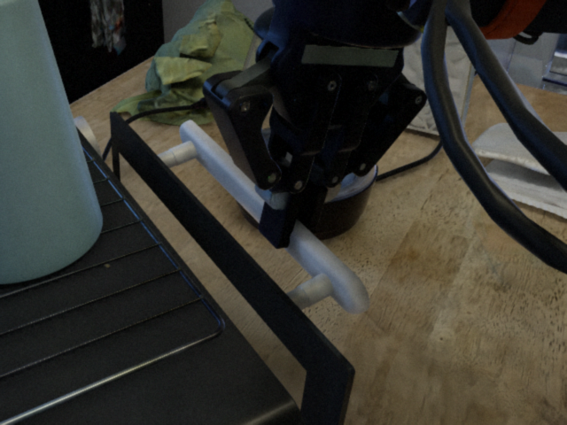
The wire rack @ (34, 413) is at a depth of 26.6 centimetres.
A straight line from the black toaster oven @ (263, 369) to the black power cord @ (429, 156) would be 59.0 centimetres long.
The photo places the black power cord @ (429, 156) at a depth of 83.4 centimetres.
The distance from the camera to the black toaster oven @ (263, 369) is 29.2 centimetres.
When the surface at (81, 258) and the surface at (11, 166) are compared by camera distance, the farther is the surface at (81, 258).
